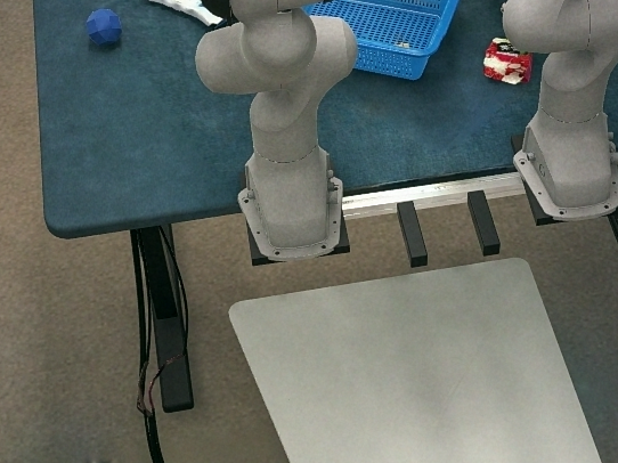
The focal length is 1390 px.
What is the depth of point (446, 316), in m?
3.006
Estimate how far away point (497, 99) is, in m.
2.622
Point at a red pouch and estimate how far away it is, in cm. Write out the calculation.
Location: (497, 67)
Opposite edges: (485, 55), (531, 66)
Apparent size = sqrt((531 - 485)**2 + (66 - 55)**2) = 47 px
Physical size ~ 9.0 cm
Depth = focal length * physical size / apparent size = 1390 * 9.0 / 47 = 266.2 cm
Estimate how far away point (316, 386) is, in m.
2.904
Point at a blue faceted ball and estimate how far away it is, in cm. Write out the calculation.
Location: (105, 30)
Opposite edges: (86, 27), (122, 27)
Apparent size = 122 - 86 = 36 px
Physical size ~ 6.8 cm
Depth = focal length * physical size / apparent size = 1390 * 6.8 / 36 = 262.6 cm
